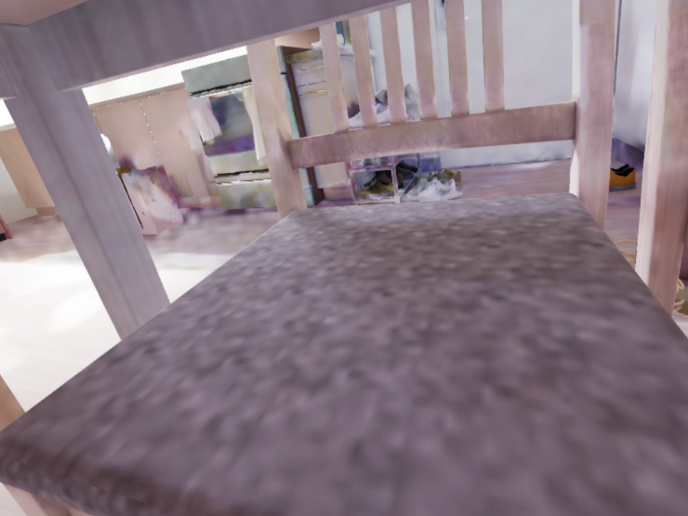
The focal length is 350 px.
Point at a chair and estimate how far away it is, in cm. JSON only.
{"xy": [531, 475], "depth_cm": 14.0}
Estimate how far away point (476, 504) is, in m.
0.134
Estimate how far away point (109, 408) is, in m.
0.213
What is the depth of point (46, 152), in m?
0.398
